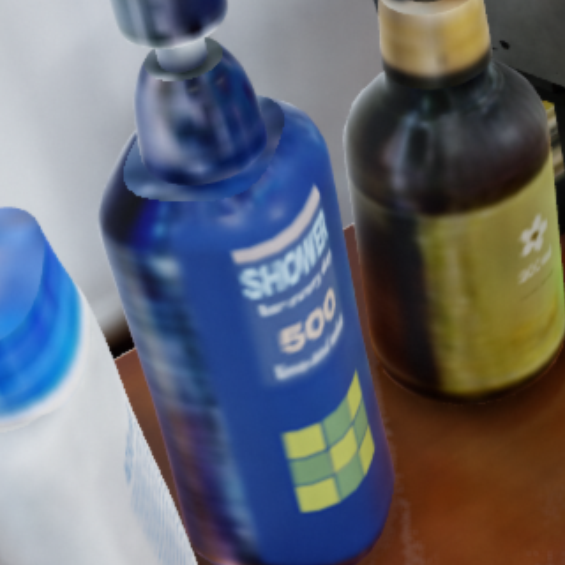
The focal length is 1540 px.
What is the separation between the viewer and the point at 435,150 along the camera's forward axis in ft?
1.683

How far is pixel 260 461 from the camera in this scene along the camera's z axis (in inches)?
19.70

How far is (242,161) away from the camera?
442 millimetres

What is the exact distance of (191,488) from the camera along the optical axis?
1.714ft

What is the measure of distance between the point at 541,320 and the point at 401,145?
0.096 metres

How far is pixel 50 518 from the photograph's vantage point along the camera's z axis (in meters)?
0.379

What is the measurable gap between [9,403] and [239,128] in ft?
0.365

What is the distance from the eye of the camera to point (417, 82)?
50.8cm

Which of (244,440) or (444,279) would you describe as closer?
(244,440)

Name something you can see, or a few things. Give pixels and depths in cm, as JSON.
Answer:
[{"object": "blue pump bottle", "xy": [295, 396], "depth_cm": 48.0}, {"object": "dark brown pump bottle", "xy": [451, 301], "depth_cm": 54.7}]

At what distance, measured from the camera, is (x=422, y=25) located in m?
0.494

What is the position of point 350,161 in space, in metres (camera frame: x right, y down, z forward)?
(0.024, -0.042, 0.537)

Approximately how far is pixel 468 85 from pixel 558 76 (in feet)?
0.180

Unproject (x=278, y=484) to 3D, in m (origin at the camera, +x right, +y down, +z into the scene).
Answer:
(-0.001, 0.066, 0.507)

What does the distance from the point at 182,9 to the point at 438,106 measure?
0.432 ft

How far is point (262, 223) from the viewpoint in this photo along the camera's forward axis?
0.436 meters
